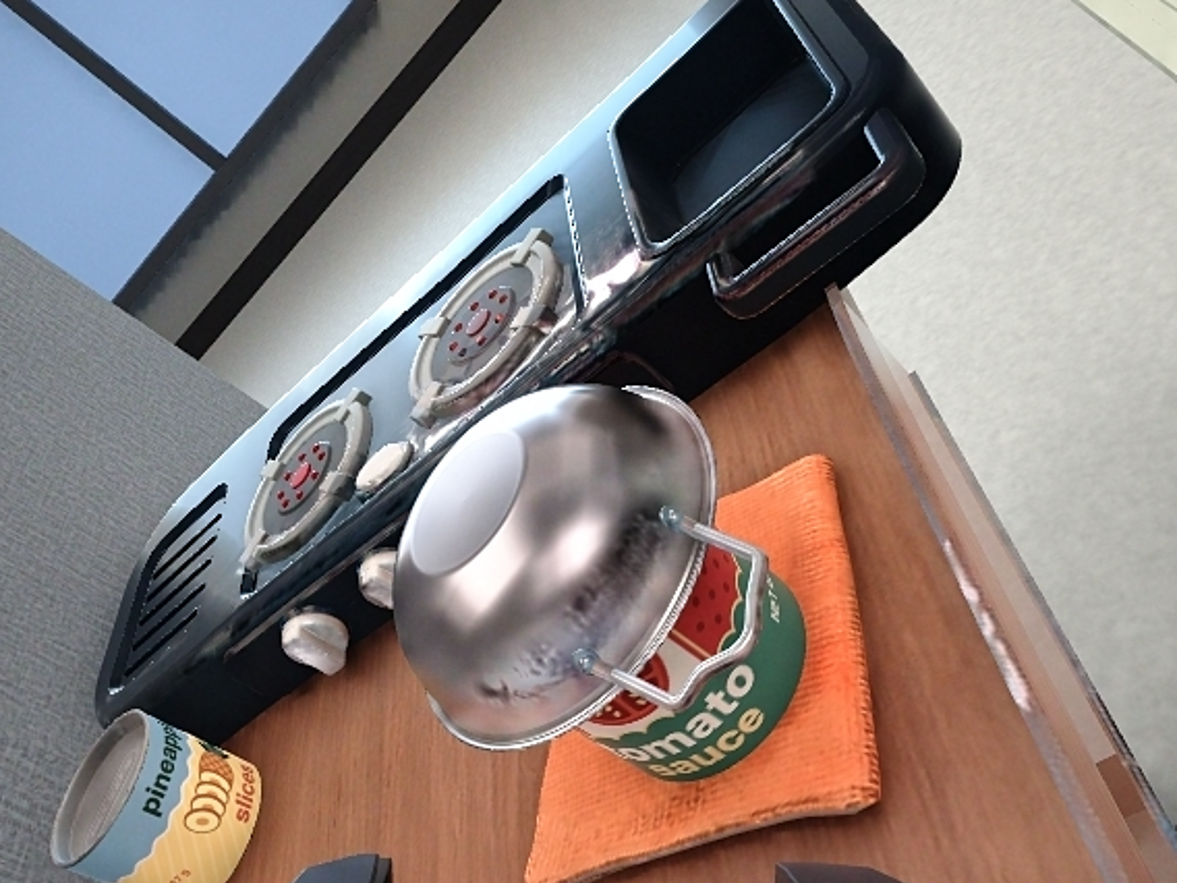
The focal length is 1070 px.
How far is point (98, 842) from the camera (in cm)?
40.0
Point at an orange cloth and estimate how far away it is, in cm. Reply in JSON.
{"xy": [572, 836], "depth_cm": 29.3}
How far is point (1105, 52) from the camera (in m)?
1.321
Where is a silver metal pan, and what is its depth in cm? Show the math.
Position in the image: (494, 620)
Opposite edges: (404, 650), (716, 497)
Span in pixels = sqrt((716 - 404)^2 + (650 - 497)^2) = 347 px
Physical span: about 7.9 cm
Distance from the camera = focal length * physical span / span in pixels = 1070 * 7.9 / 347 = 24.4 cm
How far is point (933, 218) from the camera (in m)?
1.389
